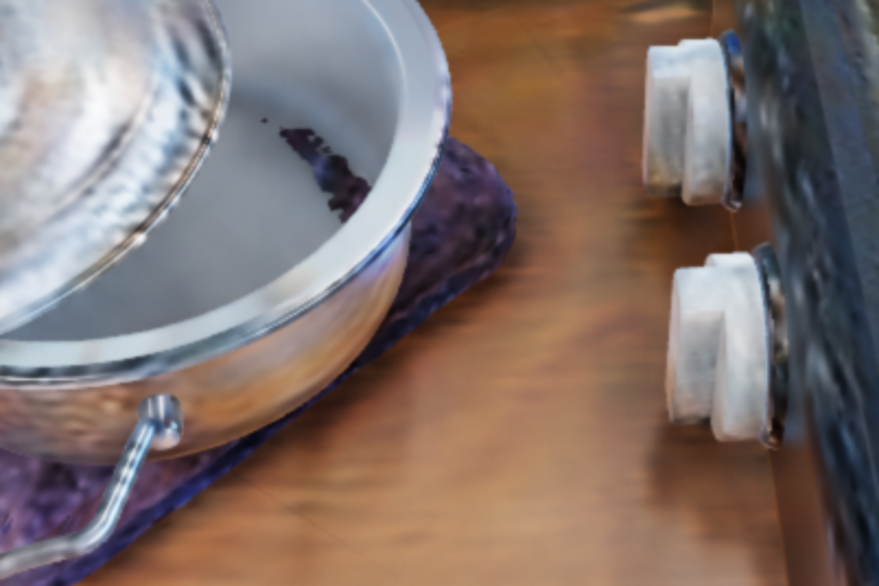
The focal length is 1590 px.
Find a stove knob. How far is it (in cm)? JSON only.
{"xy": [733, 353], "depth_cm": 22.5}
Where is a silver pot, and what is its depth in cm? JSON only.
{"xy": [219, 331], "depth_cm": 20.7}
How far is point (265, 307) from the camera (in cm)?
21.0
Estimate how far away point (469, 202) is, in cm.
26.9
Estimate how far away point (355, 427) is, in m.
0.251
